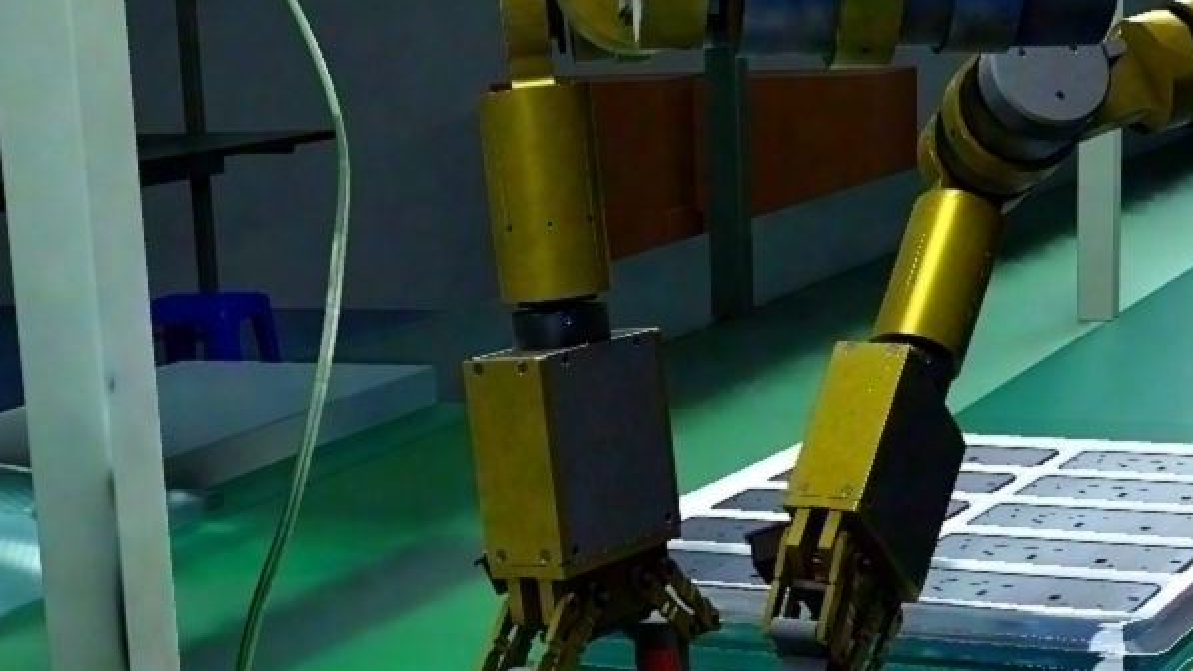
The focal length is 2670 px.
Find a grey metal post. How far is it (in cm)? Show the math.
Location: (82, 486)
Edges: (26, 422), (157, 406)
Apparent span = sqrt((157 - 26)^2 + (422 - 406)^2) = 132 px
True span ≈ 5.9 cm
Depth = focal length * true span / apparent span = 2670 * 5.9 / 132 = 119.3 cm
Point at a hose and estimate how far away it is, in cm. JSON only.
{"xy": [314, 410], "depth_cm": 128.7}
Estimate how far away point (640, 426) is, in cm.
115.5
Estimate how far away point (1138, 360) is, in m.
2.700
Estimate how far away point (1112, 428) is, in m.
2.338
